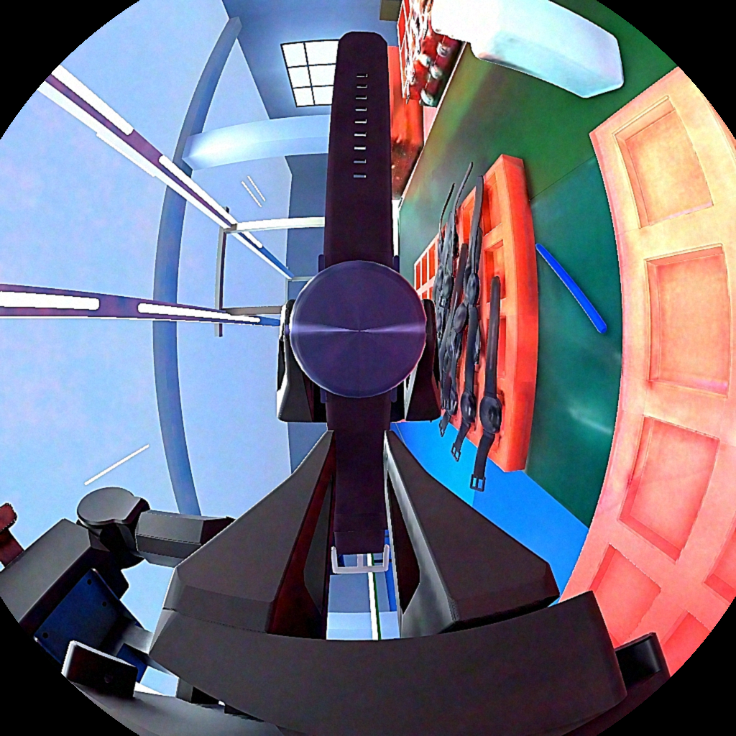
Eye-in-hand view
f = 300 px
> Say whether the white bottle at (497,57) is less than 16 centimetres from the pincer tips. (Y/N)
N
